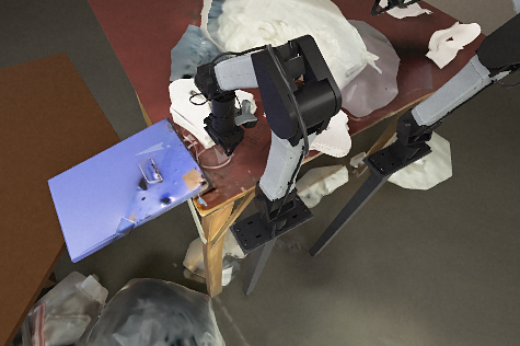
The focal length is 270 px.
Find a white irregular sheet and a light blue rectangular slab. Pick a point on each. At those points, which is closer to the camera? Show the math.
White irregular sheet: at (462, 36), depth ≈ 112.6 cm
Light blue rectangular slab: at (124, 184), depth ≈ 75.0 cm
Compare the depths: 75.0 < 112.6
Closer to the camera: light blue rectangular slab
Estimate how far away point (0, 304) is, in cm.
60.3
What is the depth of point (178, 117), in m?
0.872
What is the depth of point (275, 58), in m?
0.323
